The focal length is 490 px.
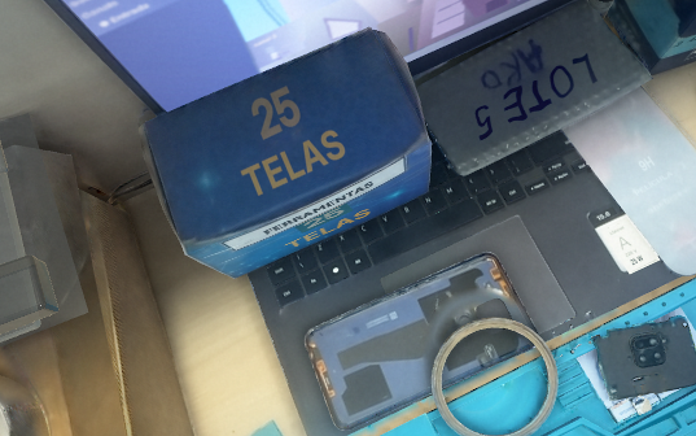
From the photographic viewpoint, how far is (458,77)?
41.2cm

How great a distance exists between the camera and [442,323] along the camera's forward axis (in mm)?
362

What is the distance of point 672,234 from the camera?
0.359m

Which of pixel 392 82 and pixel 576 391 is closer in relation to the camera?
pixel 392 82

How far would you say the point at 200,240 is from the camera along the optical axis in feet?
1.008

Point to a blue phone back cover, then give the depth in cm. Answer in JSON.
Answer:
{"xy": [363, 354], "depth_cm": 36.3}

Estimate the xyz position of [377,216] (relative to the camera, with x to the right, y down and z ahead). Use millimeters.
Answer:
(24, -2, 396)

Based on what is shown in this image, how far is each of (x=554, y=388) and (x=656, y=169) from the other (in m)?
0.187

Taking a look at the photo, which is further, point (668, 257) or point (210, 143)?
point (668, 257)

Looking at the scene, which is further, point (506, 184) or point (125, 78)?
point (506, 184)

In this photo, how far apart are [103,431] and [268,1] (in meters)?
0.263

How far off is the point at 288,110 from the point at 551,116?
21.4 centimetres

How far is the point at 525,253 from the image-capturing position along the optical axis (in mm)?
372

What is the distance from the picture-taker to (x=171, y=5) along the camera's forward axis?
0.268 m

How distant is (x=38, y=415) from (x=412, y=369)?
23.0 cm

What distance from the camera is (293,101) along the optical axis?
12.90 inches

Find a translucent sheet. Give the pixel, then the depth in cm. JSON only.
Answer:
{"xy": [683, 190], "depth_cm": 36.7}

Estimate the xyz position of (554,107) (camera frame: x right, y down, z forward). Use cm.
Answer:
(16.7, -9.0, 39.0)

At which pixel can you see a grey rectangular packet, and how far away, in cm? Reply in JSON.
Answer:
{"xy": [512, 103], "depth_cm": 39.7}

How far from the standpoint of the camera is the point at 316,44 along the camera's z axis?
340 millimetres
